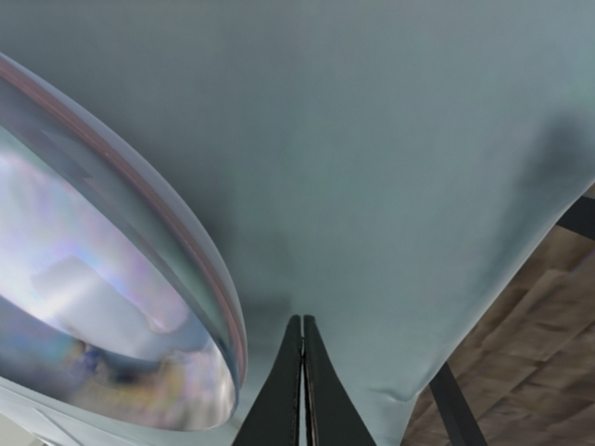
Q: Say how far the spot at <73, 231> is from the spot at <87, 265>. Answer in mm. Digits only.
A: 24
Q: Quick check: how far is the spot at <170, 249> from the spot at <61, 345>? Answer in mm. Digits only.
A: 221
Q: From the camera, how far is the spot at <59, 303>? Answer in mm. Digits only.
A: 136
Q: Camera distance of the spot at <297, 359>? Answer in mm. Digits only.
A: 64
Q: When you look at this picture and think about how far things are from the camera, which would you say is nearer, the spot at <87, 265> or the spot at <225, 341>?
A: spot at <225, 341>
Q: Can you measure the spot at <297, 359> to the spot at <225, 341>? Answer in mm. Digits only.
A: 26
Q: Could you estimate how far the spot at <61, 345> is from the camera? Answer in mm. Digits only.
A: 161
Q: From this vantage point, how far off is the spot at <73, 231>? Answer in mm. Digits only.
A: 94
